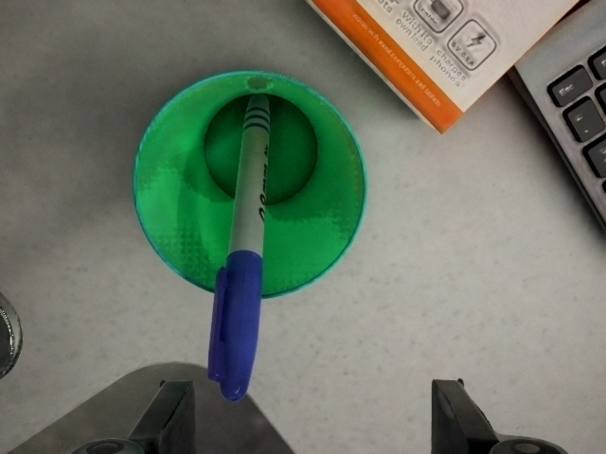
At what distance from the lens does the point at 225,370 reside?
21.0 centimetres

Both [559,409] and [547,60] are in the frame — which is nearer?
[547,60]

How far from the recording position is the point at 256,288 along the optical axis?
0.230 metres

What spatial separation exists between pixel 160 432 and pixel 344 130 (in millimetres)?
144

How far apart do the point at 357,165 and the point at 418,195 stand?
0.267 ft

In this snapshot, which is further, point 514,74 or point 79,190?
point 79,190

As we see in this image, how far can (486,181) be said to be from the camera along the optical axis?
31.5 cm

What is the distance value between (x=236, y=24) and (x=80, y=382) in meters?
0.183

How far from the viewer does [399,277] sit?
326 mm

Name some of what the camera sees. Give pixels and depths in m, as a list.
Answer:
- marker (252, 146): 0.272 m

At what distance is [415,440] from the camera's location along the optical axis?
349mm

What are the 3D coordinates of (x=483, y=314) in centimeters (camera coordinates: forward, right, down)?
(33.2, 8.4, 4.1)

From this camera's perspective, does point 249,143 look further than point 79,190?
No

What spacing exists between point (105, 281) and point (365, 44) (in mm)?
161

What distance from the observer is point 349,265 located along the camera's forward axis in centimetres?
32.4

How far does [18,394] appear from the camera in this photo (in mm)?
340

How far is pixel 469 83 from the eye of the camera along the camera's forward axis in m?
0.261

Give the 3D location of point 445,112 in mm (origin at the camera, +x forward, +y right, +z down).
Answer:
(263, 53, -43)
